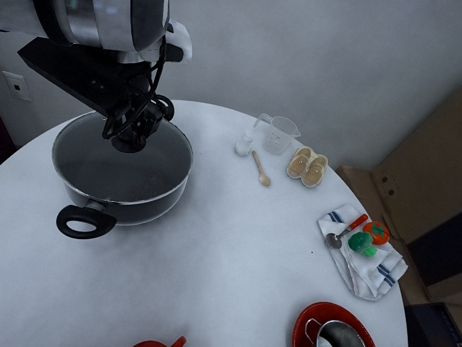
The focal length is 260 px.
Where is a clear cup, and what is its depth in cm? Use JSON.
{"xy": [279, 128], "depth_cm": 80.4}
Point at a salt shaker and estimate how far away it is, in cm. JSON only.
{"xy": [243, 144], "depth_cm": 72.0}
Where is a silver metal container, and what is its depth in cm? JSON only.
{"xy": [340, 331], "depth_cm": 47.0}
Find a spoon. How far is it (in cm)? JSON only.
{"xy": [362, 218], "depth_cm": 70.5}
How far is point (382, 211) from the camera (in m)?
1.071
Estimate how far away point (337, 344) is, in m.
0.487
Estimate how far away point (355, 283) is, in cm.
56.3
